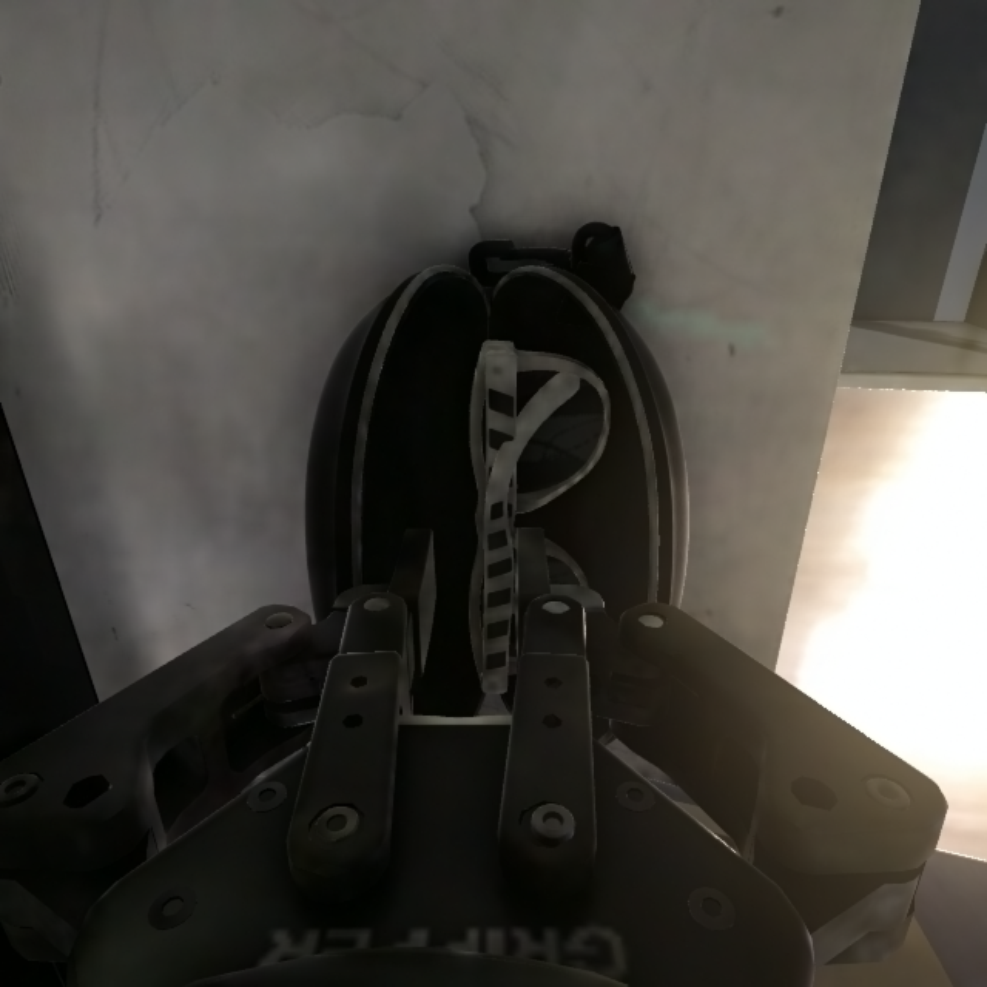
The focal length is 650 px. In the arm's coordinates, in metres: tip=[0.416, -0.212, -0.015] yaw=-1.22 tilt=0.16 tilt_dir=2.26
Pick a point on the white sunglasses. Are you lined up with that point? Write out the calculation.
White sunglasses: at (566, 409)
Spot straight below the gripper: (485, 531)
Error right in the image ≈ 0.022 m
Error up in the image ≈ 0.034 m
Image right, in the arm's axes = (cos(yaw), sin(yaw)) = (cos(-1.22), sin(-1.22)) = (0.344, -0.939)
Image up, in the arm's axes = (-sin(yaw), cos(yaw)) = (0.939, 0.344)
Move = error right × image right + error up × image up = 0.022 × (0.344, -0.939) + 0.034 × (0.939, 0.344) = (0.039, -0.009) m
Target = tip + move = (0.416, -0.212) + (0.039, -0.009) = (0.455, -0.221) m
Length of the move = √(0.039² + (-0.009)²) = 0.040 m
Lined up (within 0.02 m)? 0.040 ≥ 0.02, so no
